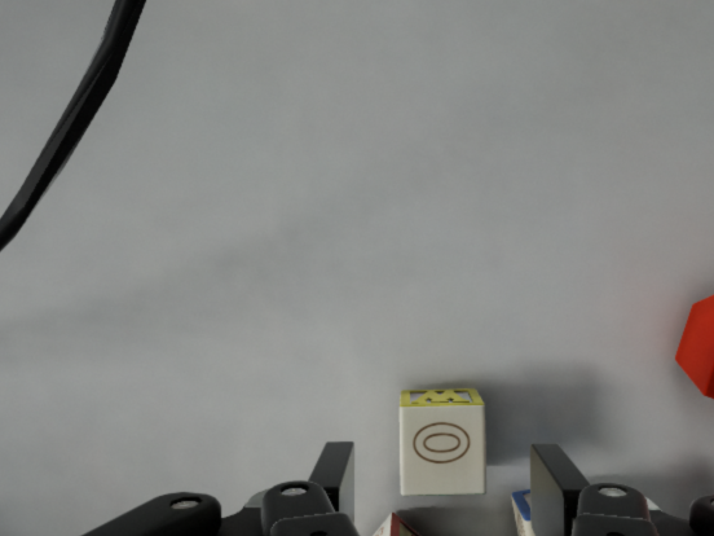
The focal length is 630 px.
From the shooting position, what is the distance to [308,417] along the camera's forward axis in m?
0.249

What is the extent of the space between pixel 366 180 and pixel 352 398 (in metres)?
0.086

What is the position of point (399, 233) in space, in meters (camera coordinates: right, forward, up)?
(0.017, 0.248, 0.014)

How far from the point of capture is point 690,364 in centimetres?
22.2

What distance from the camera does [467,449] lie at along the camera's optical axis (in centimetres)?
21.3

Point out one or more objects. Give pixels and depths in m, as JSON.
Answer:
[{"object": "cube", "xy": [431, 421], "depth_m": 0.215}]

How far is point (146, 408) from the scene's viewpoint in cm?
25.5

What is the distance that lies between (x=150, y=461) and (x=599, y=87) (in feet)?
0.754

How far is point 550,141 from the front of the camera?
9.58 inches

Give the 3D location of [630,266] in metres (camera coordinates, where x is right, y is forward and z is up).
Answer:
(0.109, 0.240, 0.001)

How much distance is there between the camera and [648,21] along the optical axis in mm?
241

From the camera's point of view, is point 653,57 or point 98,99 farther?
point 653,57

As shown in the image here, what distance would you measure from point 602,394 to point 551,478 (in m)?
0.120

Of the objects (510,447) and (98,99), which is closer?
(98,99)

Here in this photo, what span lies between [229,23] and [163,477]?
0.591ft

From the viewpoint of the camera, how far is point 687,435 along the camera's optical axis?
0.236 metres

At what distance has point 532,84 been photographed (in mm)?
244
